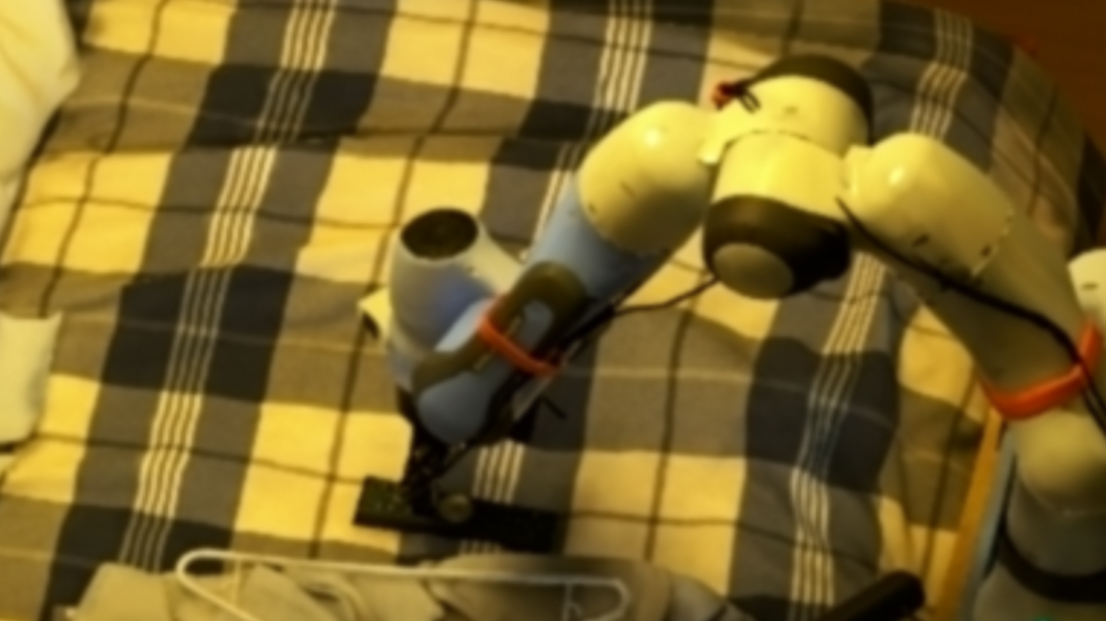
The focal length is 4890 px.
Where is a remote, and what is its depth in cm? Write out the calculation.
Location: (375, 503)
Edges: (357, 499), (554, 537)
Span in the image = √((554 - 357)² + (537 - 499)²) = 201 px
True span ≈ 18.9 cm
Depth = focal length · true span / span in the image = 4890 · 18.9 / 201 = 459.8 cm
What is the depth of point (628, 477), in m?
4.628
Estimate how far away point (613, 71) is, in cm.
486.1
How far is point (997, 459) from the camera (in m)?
4.466
